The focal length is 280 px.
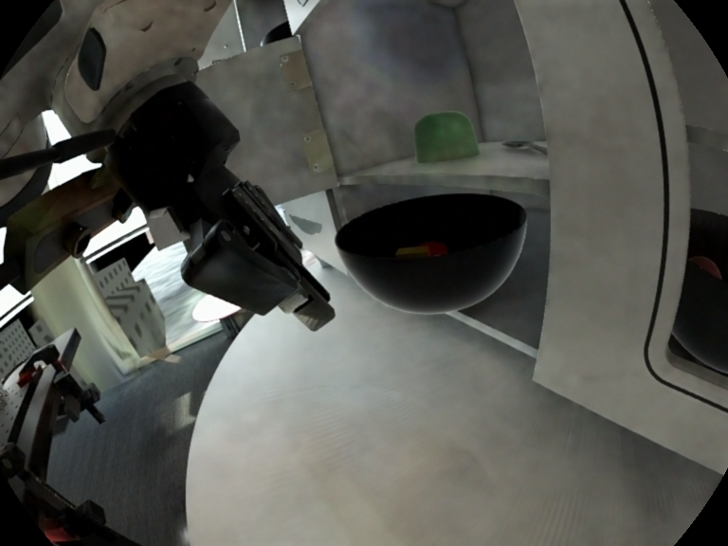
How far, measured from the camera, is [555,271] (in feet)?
0.379

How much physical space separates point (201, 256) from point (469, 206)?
274 mm

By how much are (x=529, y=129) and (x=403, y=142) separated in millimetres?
201

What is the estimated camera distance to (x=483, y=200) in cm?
27.8

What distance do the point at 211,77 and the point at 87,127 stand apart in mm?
204

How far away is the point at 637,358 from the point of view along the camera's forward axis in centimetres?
8.5

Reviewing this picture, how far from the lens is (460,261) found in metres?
0.169

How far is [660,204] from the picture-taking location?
61 mm

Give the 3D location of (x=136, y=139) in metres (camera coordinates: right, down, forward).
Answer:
(-0.110, -0.065, 0.096)

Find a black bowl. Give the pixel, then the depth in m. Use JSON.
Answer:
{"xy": [482, 268], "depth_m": 0.175}

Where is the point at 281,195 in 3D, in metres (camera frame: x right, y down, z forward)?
(-0.090, -0.084, 0.293)

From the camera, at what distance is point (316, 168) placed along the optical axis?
11.18 inches

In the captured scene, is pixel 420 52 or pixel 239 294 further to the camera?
pixel 420 52

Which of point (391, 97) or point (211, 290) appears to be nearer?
point (211, 290)

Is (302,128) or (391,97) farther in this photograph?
(391,97)

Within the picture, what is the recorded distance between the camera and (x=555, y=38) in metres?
0.064

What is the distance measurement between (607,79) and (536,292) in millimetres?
189

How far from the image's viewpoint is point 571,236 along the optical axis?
4.00 inches
